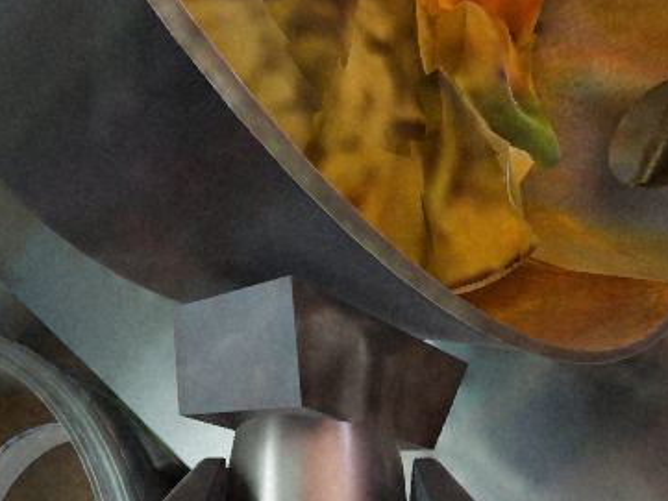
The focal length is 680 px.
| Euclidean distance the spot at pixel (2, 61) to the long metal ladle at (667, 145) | 201 mm |
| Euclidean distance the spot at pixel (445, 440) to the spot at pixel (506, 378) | 45 mm |
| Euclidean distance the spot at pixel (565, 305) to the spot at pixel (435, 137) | 51 mm |
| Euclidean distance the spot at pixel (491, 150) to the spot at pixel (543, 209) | 51 mm |
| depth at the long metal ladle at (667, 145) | 222 mm |
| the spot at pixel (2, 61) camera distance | 86 mm |
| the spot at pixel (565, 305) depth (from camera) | 148 mm |
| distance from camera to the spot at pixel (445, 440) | 338 mm |
